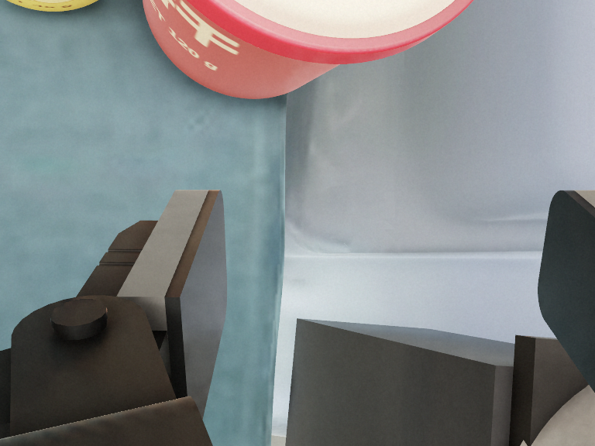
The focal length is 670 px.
Seen from the camera, the spot at (157,134) lies at a depth of 11.0 inches.
In camera coordinates, the spot at (400,406) has a depth of 16.1 inches.
The spot at (310,394) sits 22.5 inches from the camera.
The spot at (570,363) is at a depth of 12.3 inches.
The camera is separated from the spot at (412,348) by 15.8 inches.
